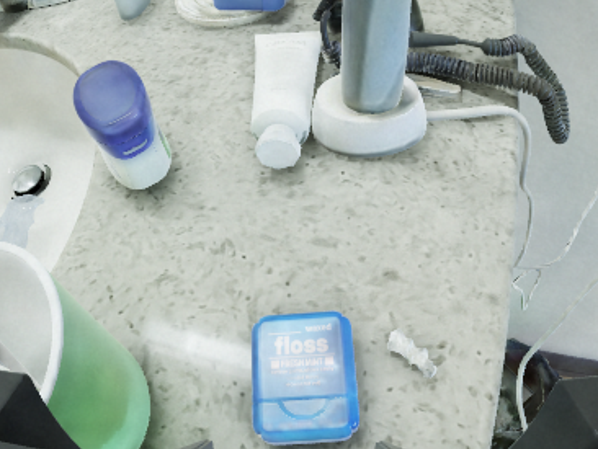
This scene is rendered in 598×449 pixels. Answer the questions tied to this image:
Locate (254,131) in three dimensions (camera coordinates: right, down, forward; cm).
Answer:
(-2.3, -4.7, 25.0)

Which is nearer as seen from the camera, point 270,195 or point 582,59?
point 270,195

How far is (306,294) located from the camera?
8.64 inches

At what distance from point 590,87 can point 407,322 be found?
1.099 feet

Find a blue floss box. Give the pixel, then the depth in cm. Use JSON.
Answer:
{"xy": [309, 389], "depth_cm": 18.0}

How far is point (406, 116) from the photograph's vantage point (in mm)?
240

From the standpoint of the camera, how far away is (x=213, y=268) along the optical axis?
0.230 meters

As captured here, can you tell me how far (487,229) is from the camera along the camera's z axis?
0.752 feet

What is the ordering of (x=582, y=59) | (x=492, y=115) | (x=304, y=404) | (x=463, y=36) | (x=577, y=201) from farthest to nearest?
(x=577, y=201) > (x=582, y=59) > (x=463, y=36) > (x=492, y=115) > (x=304, y=404)

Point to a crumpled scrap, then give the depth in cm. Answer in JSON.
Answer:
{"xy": [407, 346], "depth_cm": 19.5}

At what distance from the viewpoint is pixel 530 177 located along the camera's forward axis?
52.2cm

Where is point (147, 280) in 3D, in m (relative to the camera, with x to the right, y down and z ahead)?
(-0.072, 0.026, 0.230)

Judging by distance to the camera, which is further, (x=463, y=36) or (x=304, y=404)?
(x=463, y=36)

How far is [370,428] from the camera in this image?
7.32 inches

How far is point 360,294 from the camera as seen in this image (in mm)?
217

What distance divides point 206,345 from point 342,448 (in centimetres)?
7.3

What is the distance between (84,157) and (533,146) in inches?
18.15

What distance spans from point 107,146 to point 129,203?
0.045 meters

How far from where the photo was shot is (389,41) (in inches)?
8.00
